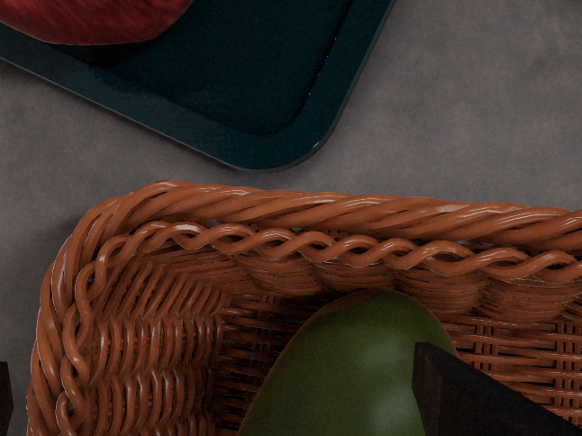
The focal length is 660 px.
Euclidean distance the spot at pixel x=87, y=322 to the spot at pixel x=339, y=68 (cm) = 11.5
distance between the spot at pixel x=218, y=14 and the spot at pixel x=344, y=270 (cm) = 11.0
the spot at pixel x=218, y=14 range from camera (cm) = 23.5
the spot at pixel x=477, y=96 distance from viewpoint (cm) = 22.3
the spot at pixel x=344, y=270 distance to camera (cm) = 18.1
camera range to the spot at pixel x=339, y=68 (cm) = 22.2
